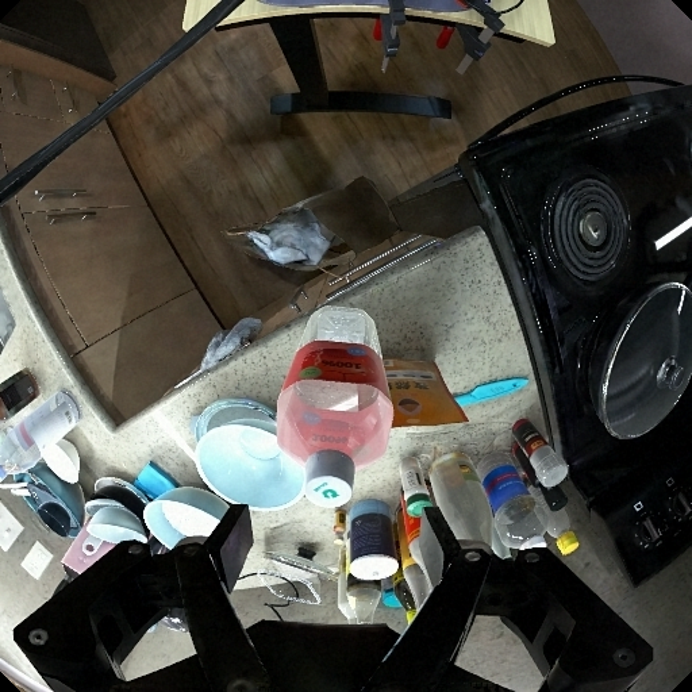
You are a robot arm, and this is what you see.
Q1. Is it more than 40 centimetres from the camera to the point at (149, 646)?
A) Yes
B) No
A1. A

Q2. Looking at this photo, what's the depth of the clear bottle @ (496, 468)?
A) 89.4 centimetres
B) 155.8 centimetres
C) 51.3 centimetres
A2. C

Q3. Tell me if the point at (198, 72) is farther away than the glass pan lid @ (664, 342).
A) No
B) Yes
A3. B

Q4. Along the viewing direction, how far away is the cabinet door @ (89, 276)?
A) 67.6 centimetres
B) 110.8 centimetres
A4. A

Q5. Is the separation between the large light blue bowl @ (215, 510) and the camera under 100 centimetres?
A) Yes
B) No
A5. A

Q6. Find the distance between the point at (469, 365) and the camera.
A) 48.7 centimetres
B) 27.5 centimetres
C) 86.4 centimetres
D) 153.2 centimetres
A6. A

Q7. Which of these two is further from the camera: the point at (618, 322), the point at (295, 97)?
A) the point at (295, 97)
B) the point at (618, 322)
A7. A

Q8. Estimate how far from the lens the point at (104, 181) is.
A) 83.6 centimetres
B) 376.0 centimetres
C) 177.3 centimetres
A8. A

